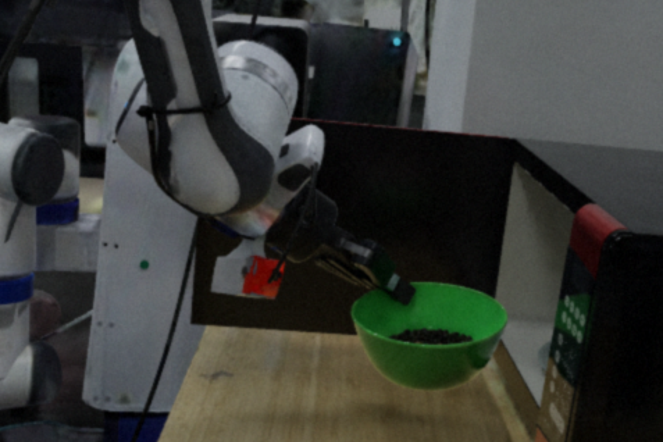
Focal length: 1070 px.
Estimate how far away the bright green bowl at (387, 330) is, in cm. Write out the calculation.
True size ≈ 14.0 cm
Edges: (358, 336), (501, 336)
Apparent size = 501 − 358 = 143 px
Distance = focal length × true size ÷ apparent size = 1070 × 14.0 ÷ 143 = 104.8 cm
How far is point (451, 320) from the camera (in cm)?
114.6
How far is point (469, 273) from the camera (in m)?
1.346
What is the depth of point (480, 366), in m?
1.048
